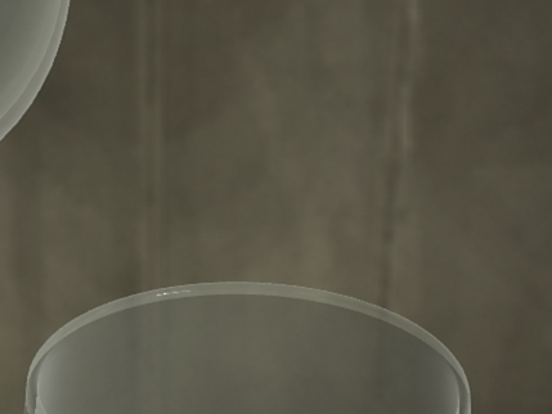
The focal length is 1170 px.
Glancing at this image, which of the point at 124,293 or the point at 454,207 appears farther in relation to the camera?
the point at 124,293

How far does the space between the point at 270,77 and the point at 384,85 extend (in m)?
0.028

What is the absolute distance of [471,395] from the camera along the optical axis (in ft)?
1.028

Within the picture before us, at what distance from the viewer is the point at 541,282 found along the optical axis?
0.300 meters

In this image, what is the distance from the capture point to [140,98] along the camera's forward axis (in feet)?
0.989

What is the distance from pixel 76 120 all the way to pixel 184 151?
0.030m

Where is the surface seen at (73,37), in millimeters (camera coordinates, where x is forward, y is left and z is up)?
(299, 52, 44)

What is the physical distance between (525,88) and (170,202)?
0.095 m

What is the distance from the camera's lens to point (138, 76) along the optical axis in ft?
0.983

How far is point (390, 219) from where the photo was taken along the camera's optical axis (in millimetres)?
302

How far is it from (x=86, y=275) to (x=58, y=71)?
0.189 feet

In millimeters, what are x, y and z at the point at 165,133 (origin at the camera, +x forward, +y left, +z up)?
(303, 29, 19)

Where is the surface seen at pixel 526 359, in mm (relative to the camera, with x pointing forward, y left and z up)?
(307, -64, -39)

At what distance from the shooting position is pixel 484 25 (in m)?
0.281

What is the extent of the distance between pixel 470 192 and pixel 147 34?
0.296 feet

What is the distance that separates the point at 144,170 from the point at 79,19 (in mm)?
43

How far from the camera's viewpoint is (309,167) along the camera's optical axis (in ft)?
0.984

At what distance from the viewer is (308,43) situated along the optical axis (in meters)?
0.289

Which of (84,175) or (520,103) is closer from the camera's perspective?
(520,103)

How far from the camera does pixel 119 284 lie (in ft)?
1.052
